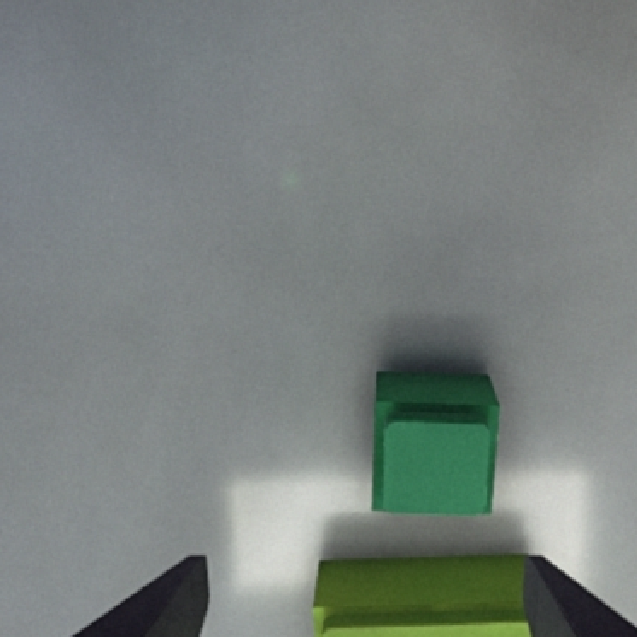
distance left right from fingers to the small green toy brick at (438, 422)?
=> 1.6 centimetres to the right.
sideways offset the spot at (227, 622) vs gripper
=> 4.6 centimetres to the left.
What is the forward (approach-axis) distance from the jaw tips to the small green toy brick at (438, 422)?
=> 5.3 centimetres.
Camera frame question: should the TCP go up or down to point at the spot at (227, 622)?
=> Down.
